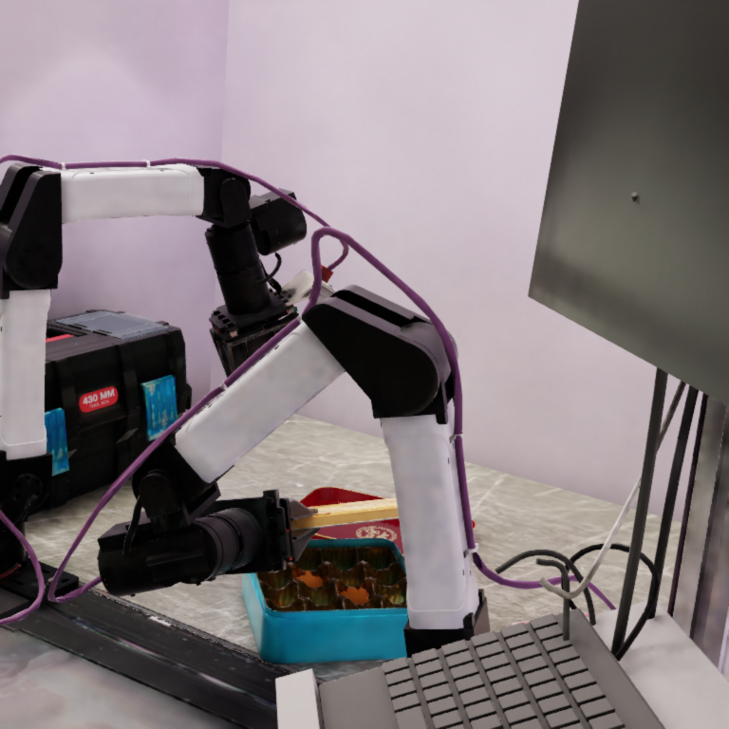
please estimate depth for the bright blue box at (300, 647)
Report lengths in feet. Leave out the unit.
4.1
How far is the bright blue box at (300, 647) from point (333, 645), in feet? Leave out the unit.
0.1
how far away is point (13, 632) from the camera in this shot
Report lengths in feet. Leave out the unit.
4.2
How far into the scene is point (333, 645), counting from the camera, in feet? Leave out the unit.
4.2
